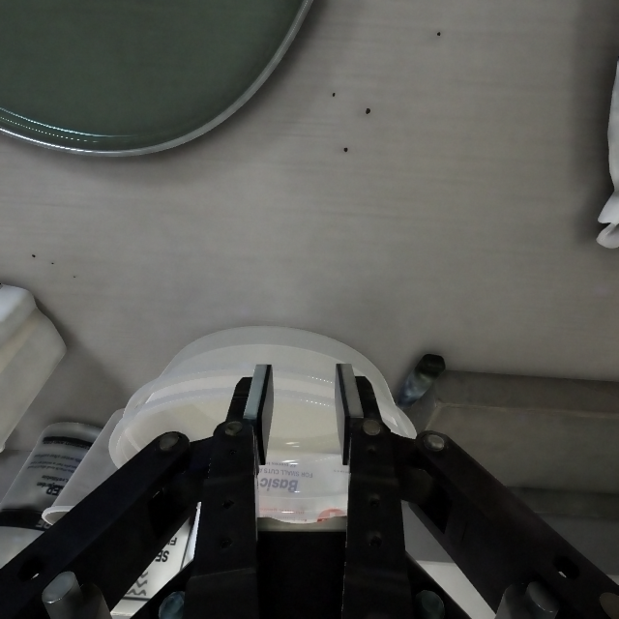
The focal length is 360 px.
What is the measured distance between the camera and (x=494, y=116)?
0.572ft

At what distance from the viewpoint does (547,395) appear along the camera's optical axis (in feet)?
1.009

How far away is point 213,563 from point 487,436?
0.407 m

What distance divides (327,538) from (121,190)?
0.216m

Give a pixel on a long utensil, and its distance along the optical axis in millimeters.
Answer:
(423, 373), 305 millimeters

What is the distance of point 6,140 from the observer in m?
0.196

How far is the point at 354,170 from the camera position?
0.197 m

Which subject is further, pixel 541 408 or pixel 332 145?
pixel 541 408

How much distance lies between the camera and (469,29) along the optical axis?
151 mm

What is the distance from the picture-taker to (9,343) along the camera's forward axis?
267 millimetres

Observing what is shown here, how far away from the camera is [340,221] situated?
0.724 feet

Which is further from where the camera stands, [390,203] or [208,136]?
[390,203]

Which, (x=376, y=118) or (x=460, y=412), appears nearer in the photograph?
(x=376, y=118)

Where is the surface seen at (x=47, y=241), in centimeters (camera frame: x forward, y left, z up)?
(24.4, 17.9, 4.7)

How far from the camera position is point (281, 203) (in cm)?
21.4

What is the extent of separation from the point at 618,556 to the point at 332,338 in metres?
0.496

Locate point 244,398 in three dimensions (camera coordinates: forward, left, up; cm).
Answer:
(13.4, 2.5, -3.4)

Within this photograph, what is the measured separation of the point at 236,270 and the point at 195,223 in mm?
43
